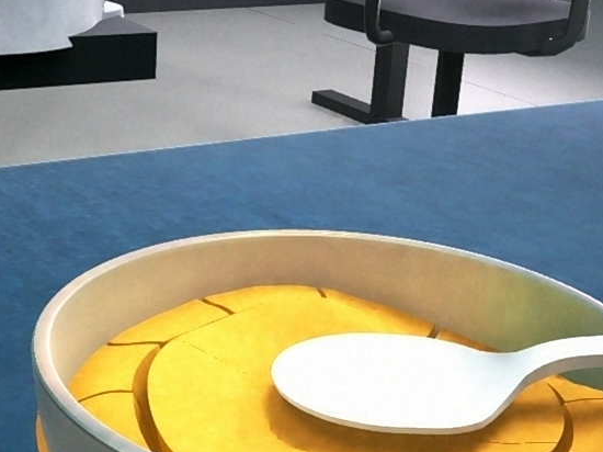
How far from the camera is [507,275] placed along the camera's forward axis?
269 millimetres

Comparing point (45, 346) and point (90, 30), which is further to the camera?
point (90, 30)

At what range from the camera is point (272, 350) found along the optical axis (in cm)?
24.9

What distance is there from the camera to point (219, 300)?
270 mm

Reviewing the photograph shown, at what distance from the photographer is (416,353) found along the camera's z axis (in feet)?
0.794

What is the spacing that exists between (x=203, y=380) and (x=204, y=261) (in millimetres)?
45

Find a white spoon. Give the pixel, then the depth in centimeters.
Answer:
(436,376), 23.8 centimeters

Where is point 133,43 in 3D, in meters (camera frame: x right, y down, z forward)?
(-0.088, -0.096, 0.648)

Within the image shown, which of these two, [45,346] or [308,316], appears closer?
[45,346]

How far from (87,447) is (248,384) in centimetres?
4.9

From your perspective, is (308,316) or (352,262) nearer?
(308,316)

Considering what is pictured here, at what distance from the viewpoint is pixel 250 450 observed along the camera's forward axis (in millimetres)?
214

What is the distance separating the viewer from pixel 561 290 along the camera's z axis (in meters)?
0.259

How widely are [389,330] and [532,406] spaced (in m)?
0.039

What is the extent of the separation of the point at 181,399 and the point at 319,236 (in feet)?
0.221

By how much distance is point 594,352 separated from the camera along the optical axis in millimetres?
225

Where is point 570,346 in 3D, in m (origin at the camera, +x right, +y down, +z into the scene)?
(0.050, 0.022, 0.228)

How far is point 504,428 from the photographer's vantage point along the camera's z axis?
22.4 cm
